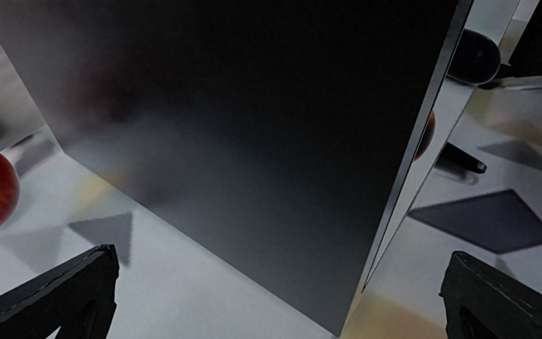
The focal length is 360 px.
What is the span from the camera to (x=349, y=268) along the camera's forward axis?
177 mm

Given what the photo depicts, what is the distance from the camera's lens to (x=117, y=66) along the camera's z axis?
192mm

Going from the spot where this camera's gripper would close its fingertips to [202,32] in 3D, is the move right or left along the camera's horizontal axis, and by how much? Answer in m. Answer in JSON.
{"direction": "left", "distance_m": 0.028}

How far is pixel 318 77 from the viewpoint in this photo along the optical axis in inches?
4.62

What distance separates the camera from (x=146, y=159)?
246 mm

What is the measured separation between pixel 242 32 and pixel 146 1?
0.050 m

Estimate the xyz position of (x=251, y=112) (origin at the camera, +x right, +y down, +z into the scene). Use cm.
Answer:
(-0.8, -2.4, 14.8)

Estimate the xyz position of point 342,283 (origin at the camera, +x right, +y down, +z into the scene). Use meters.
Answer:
(0.038, 0.060, 0.190)

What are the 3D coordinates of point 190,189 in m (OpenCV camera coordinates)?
(-0.052, 0.013, 0.233)

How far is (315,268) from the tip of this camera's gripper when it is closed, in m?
0.106

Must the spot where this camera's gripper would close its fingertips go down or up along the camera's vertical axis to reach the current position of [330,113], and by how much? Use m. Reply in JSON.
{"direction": "up", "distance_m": 0.046}

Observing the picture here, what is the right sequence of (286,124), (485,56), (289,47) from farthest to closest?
(485,56) > (286,124) > (289,47)

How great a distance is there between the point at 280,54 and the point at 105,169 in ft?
0.817

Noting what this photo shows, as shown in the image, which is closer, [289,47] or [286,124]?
[289,47]

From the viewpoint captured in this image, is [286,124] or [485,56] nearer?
[286,124]

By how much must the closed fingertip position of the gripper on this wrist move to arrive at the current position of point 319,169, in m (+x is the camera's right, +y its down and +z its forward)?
(0.018, -0.026, 0.047)

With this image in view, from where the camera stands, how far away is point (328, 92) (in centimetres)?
11.9

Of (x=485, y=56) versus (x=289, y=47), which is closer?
(x=289, y=47)

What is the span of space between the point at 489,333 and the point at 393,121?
61 mm

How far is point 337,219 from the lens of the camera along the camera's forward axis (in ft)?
0.519

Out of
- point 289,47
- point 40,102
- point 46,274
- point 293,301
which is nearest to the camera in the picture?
point 46,274

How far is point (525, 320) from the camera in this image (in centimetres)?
6.3

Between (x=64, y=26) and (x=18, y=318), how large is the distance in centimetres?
18.7

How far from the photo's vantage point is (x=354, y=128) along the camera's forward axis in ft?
0.399

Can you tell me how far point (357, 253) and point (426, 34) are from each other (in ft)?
0.344

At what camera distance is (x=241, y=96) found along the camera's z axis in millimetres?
146

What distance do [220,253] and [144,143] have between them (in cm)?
10.0
